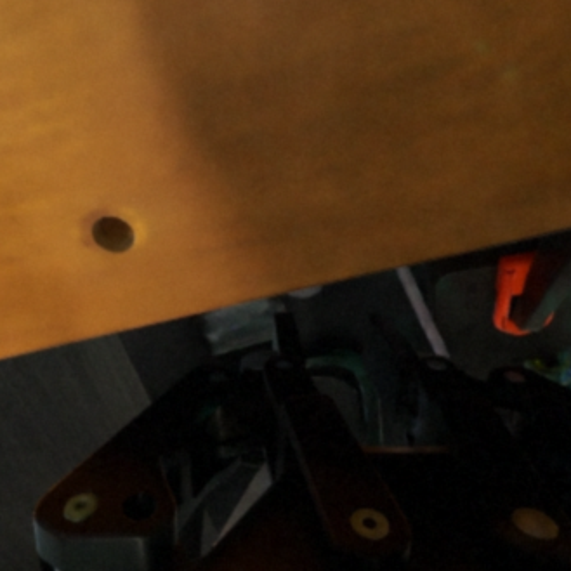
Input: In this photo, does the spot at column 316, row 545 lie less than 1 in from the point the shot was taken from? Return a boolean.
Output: False
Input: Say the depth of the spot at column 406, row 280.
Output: 7.5 in.
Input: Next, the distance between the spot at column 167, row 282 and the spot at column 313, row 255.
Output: 1.1 in.
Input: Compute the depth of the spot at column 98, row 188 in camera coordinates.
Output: 3.0 in.
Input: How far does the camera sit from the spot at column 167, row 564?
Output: 3.1 in.
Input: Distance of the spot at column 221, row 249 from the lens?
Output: 3.4 in.
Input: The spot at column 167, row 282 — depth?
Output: 3.6 in.
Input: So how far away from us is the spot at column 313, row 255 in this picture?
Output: 3.5 in.
